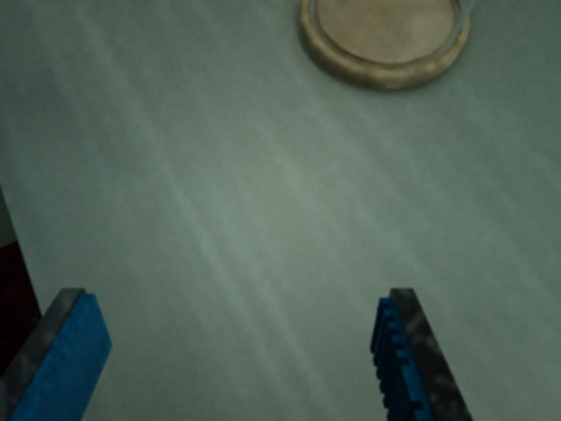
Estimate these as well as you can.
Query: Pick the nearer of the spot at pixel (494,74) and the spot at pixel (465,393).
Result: The spot at pixel (465,393)
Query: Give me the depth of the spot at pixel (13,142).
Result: 344 millimeters
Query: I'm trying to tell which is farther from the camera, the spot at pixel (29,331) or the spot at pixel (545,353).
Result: The spot at pixel (29,331)
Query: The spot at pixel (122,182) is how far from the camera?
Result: 330 millimeters
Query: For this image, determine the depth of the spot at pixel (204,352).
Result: 281 millimeters
